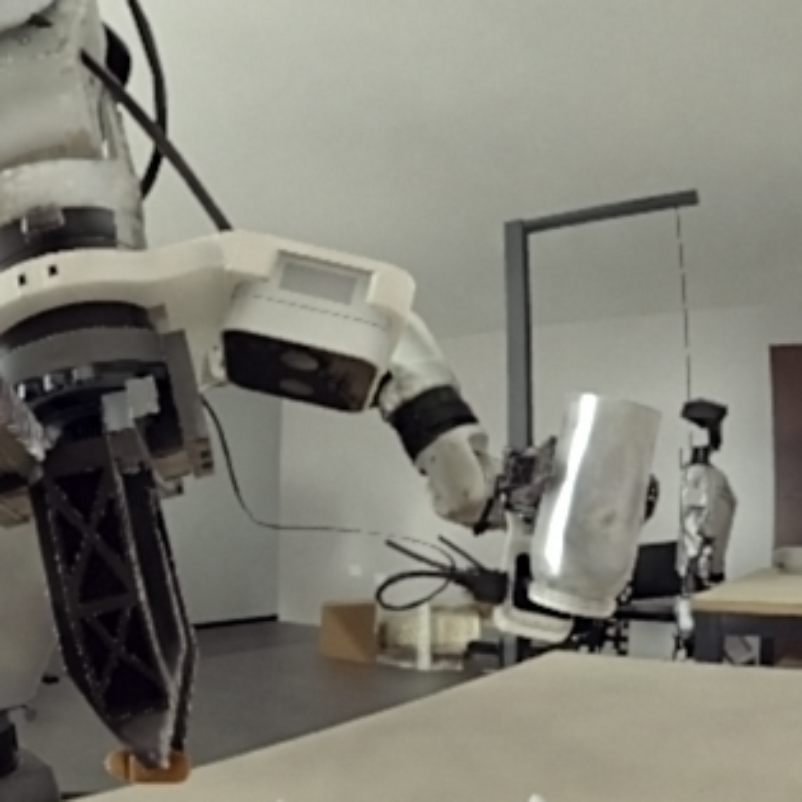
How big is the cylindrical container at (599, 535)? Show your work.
True size: about 10.7 cm
Edge pixels: (569, 610), (618, 397)
Apparent size = sqrt((618 - 569)^2 + (610 - 397)^2) = 219 px
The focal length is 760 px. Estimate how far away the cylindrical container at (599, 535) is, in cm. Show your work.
Depth = focal length * true size / apparent size = 760 * 10.7 / 219 = 37.1 cm
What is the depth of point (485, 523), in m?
0.53
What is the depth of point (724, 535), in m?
1.88
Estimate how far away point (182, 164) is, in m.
0.22
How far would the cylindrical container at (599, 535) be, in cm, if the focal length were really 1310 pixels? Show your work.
Depth = focal length * true size / apparent size = 1310 * 10.7 / 219 = 64.0 cm
